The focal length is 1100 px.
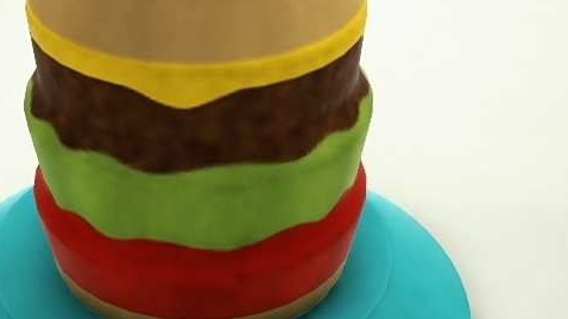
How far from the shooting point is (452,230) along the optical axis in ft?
0.711

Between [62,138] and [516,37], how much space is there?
167mm

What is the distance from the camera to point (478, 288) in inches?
7.95

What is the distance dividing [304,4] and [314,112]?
15 millimetres

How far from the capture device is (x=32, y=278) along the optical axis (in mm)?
177

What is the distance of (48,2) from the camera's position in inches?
5.84

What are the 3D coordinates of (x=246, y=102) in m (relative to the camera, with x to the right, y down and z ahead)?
(-0.005, -0.007, 0.144)

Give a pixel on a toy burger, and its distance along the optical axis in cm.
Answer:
(140, 103), 14.3 cm

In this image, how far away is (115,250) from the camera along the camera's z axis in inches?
6.17

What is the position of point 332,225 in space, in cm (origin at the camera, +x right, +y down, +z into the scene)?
(0.7, 1.0, 16.4)

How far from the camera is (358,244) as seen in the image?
0.615 feet

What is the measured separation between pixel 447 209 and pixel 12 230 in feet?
0.285

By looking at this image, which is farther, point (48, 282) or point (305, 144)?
point (48, 282)

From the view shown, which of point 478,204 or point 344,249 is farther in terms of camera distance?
point 478,204

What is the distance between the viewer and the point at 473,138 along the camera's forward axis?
24.6 cm

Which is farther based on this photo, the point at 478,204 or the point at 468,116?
the point at 468,116

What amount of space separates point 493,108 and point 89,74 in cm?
13.6

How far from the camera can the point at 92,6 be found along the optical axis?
5.61 inches
